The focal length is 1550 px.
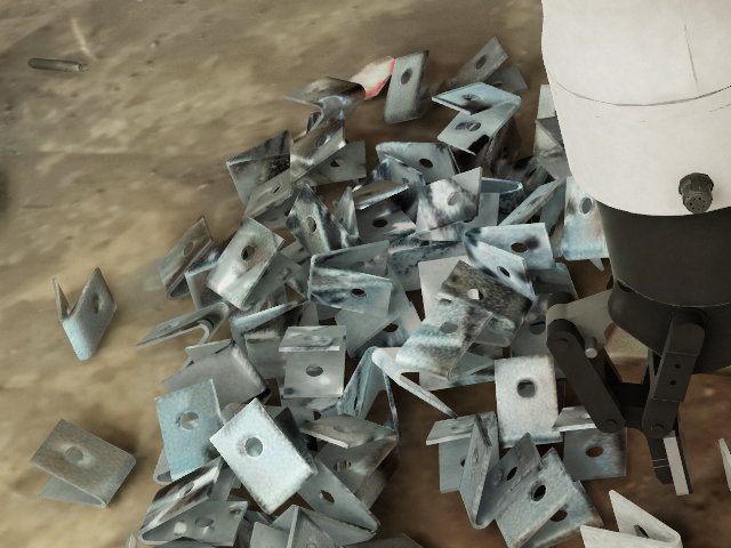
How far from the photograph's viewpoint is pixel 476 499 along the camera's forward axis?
0.683 meters

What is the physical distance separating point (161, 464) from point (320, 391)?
0.084 metres

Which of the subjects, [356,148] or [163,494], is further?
[356,148]

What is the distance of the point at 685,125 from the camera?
0.498 metres

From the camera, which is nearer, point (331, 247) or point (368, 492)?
point (368, 492)

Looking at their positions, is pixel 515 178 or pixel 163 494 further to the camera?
pixel 515 178

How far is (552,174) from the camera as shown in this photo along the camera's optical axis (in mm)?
822

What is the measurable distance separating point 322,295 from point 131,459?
12.6 centimetres

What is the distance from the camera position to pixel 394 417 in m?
0.741

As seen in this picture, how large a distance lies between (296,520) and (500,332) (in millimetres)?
147

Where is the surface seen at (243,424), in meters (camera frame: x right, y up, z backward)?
(-0.053, -0.065, -0.676)

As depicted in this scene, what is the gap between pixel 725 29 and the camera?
483mm

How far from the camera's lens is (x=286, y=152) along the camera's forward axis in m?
0.913

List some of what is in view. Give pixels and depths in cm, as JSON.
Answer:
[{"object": "open bracket", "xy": [407, 98], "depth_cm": 91.9}]

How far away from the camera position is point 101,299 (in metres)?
0.852

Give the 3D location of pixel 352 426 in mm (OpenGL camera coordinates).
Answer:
(-6, -69, -704)

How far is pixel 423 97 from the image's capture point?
942 millimetres

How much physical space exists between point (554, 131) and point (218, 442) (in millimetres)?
253
